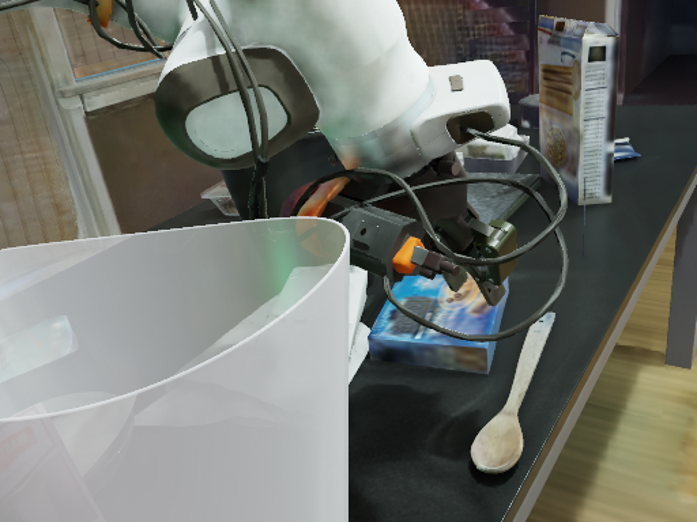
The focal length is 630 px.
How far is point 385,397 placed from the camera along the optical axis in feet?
2.371

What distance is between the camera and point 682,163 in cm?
126.1

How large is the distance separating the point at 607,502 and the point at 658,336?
74.5 cm

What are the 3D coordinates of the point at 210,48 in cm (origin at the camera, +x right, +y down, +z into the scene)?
(-8.7, -13.4, 39.9)

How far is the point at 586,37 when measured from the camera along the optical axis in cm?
103.4

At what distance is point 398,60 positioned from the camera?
1.349 feet

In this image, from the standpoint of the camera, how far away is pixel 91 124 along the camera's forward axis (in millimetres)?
1826

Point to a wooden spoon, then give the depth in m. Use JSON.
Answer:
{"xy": [496, 439], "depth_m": 0.626}

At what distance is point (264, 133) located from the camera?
1.209 ft

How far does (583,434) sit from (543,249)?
88.2 cm

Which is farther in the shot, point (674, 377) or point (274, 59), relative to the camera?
point (674, 377)

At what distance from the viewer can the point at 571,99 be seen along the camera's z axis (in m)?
1.099

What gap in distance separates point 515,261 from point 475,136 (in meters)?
0.131

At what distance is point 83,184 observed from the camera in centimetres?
181.8

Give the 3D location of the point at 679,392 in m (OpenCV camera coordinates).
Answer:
(0.927, 0.367, 1.773)

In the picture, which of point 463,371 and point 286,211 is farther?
point 463,371

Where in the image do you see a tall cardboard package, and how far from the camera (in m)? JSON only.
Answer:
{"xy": [564, 84], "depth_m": 1.115}

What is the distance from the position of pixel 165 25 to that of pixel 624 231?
31.47 inches

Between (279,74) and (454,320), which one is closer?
(279,74)
